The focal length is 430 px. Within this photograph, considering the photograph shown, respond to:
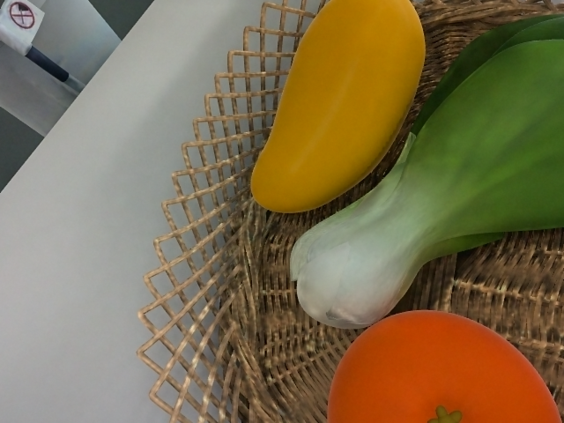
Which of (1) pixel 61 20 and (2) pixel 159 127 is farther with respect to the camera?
(1) pixel 61 20

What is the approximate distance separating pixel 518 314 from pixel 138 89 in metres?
0.286

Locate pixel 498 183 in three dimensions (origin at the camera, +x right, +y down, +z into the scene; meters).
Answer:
(0.087, -0.011, 0.173)

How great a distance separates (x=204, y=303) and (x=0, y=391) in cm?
13.8

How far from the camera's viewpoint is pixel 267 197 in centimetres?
21.0

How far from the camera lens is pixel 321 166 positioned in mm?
198

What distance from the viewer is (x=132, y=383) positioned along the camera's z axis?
0.238m

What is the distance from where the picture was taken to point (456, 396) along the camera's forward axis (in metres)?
0.125

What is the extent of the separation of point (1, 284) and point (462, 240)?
0.949 ft

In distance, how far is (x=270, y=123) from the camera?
27.9 centimetres

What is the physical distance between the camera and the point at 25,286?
28.4cm

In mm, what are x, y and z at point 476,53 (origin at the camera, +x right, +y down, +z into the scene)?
(95, -78, 211)

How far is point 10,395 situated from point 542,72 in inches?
12.81

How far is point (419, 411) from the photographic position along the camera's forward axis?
12.6cm

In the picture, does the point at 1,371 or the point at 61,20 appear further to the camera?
the point at 61,20

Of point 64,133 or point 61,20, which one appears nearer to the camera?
point 64,133

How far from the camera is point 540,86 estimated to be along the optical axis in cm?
17.3
